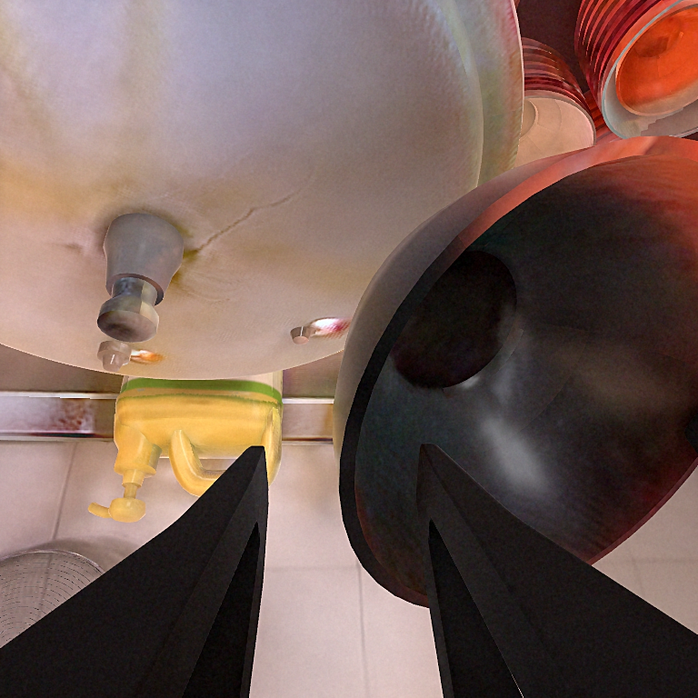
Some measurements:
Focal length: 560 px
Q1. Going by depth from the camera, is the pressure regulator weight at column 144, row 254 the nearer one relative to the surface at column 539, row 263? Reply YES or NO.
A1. NO

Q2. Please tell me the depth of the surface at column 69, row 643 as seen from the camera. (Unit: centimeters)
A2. Roughly 5.2cm from the viewpoint.

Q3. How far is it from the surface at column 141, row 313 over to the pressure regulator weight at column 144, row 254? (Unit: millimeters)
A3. I get 24mm.

